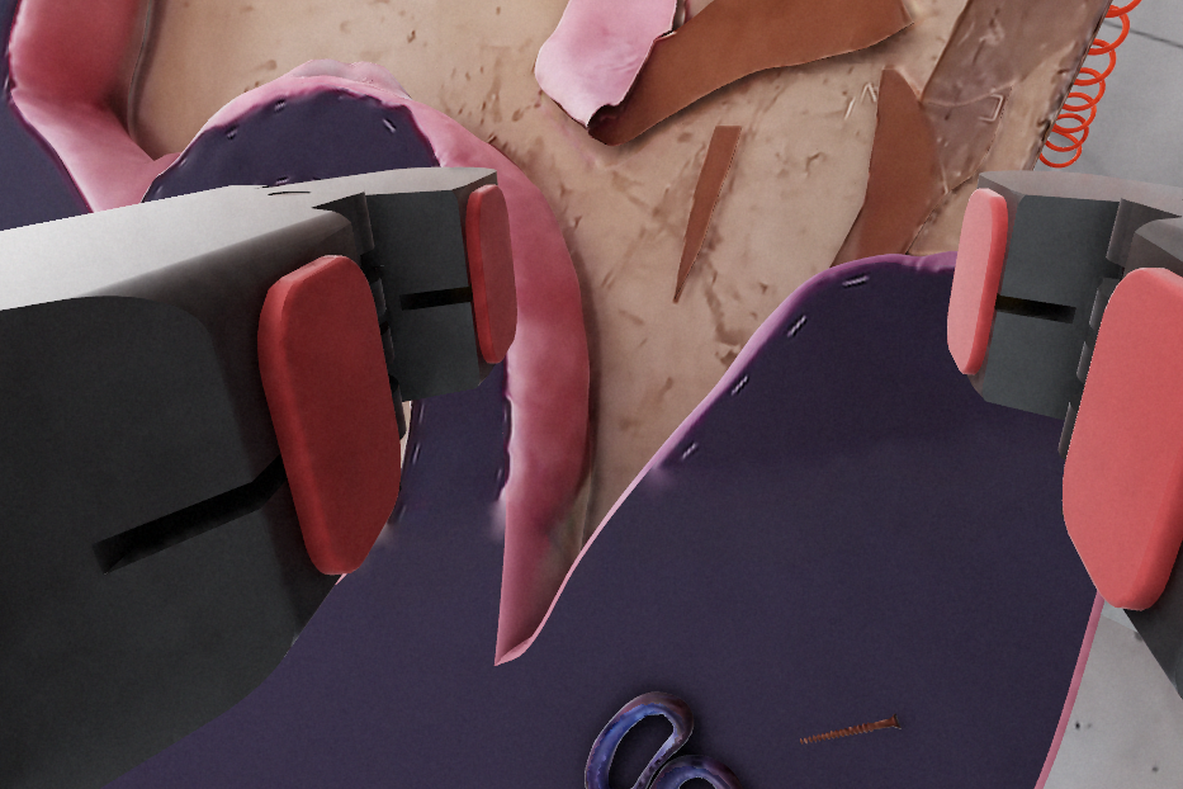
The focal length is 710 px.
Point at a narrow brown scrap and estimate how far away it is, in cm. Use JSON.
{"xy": [708, 184], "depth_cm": 42.7}
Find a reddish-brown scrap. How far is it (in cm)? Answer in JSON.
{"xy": [950, 141], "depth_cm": 37.4}
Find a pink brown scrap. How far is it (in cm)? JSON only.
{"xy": [647, 74], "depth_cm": 43.3}
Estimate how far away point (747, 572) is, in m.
0.34
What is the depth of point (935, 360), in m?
0.30
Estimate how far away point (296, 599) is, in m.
0.07
